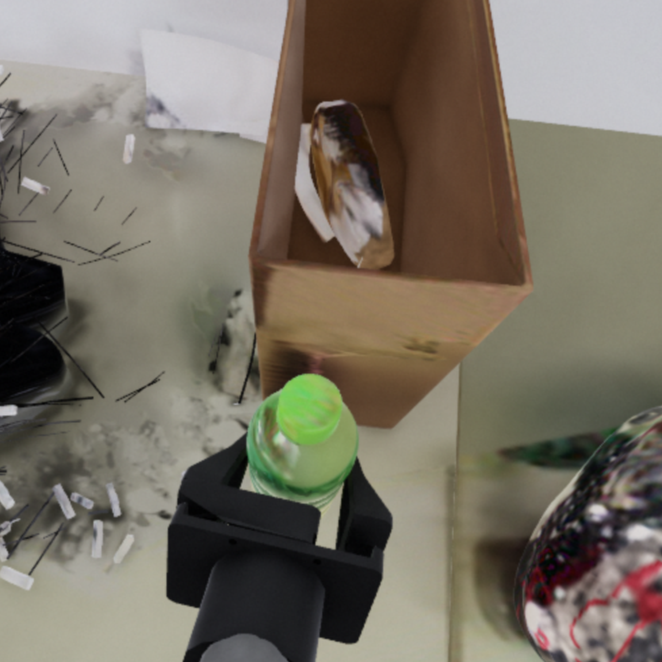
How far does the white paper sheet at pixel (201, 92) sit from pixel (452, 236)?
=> 34.9 centimetres
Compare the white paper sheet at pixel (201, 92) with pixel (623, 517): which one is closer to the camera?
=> pixel (623, 517)
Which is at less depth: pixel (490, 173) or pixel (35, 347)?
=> pixel (490, 173)
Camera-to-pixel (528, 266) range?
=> 31.3 centimetres
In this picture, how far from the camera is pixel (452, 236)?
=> 42.4 centimetres
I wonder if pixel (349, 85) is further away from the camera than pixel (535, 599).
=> yes
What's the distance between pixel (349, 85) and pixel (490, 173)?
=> 33.7 centimetres
